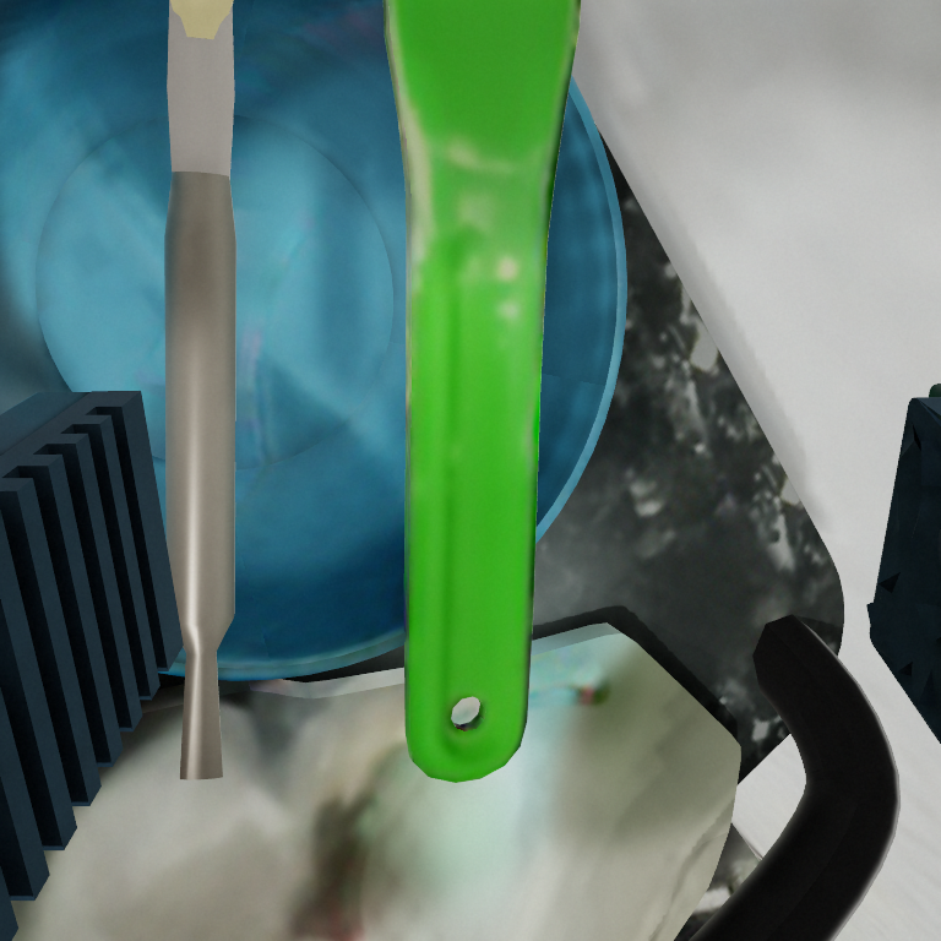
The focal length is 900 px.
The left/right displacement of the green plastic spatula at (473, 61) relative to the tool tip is 5 mm to the left.
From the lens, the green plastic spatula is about 121 mm away.
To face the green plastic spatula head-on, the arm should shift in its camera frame up.
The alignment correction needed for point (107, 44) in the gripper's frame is 63 mm to the left and 41 mm up.
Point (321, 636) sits 69 mm from the gripper's fingertips.
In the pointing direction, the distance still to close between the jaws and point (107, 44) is 86 mm.
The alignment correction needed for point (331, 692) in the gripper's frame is 36 mm to the left and 85 mm down.
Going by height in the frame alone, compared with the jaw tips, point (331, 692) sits lower.
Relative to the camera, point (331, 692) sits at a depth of 194 mm.
